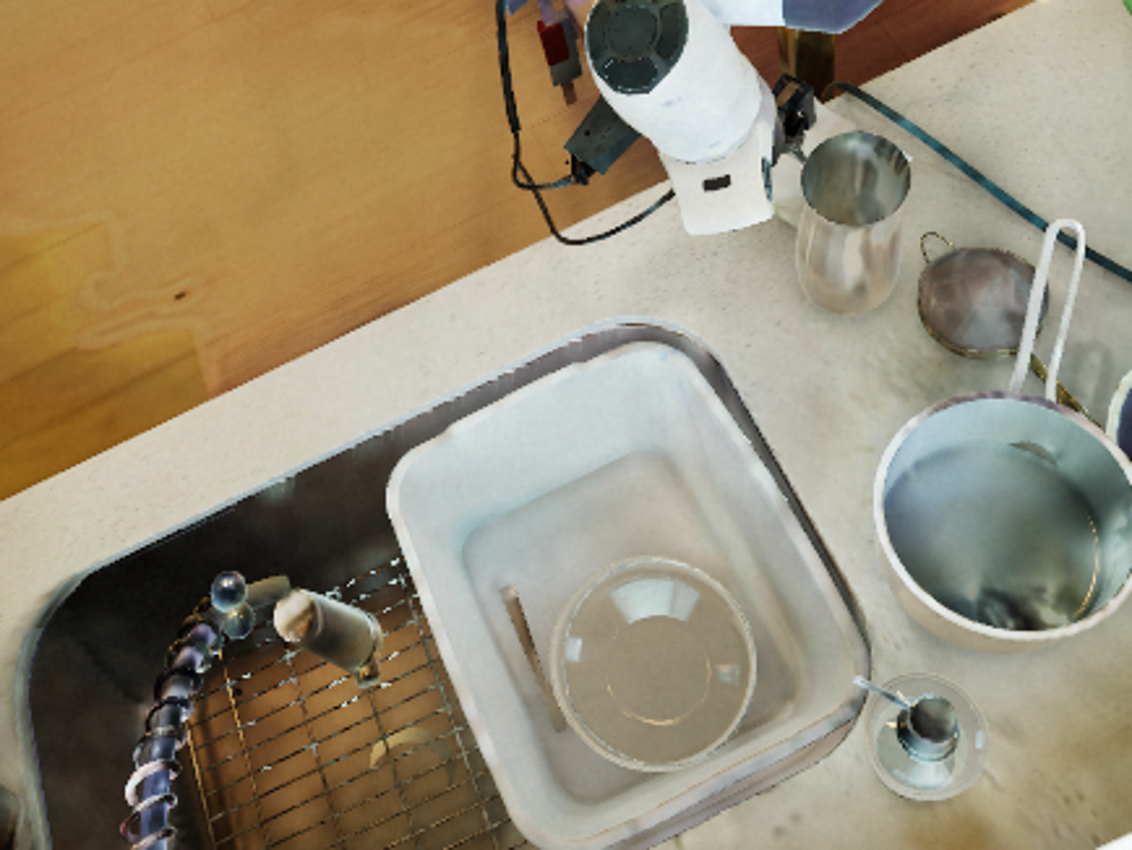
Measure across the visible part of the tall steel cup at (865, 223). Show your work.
Physical size: about 7.5 cm
Edges: (801, 219), (901, 226)
Apparent size = sqrt((901 - 801)^2 + (226 - 219)^2) = 100 px
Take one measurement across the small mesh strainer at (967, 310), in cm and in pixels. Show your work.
Physical size: about 8.8 cm
Edges: (958, 354), (980, 248)
Apparent size = sqrt((980 - 958)^2 + (354 - 248)^2) = 108 px
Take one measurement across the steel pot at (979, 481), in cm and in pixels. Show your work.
Physical size: about 14.9 cm
Edges: (876, 475), (1092, 424)
Apparent size = sqrt((1092 - 876)^2 + (475 - 424)^2) = 222 px
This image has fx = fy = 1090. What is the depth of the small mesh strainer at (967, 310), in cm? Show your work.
Depth = focal length * physical size / apparent size = 1090 * 8.8 / 108 = 88.8 cm
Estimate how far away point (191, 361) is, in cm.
215.5
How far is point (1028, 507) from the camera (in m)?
0.83
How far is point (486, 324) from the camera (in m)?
1.01
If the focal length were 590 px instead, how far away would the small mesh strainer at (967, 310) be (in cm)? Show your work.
Depth = focal length * physical size / apparent size = 590 * 8.8 / 108 = 48.1 cm
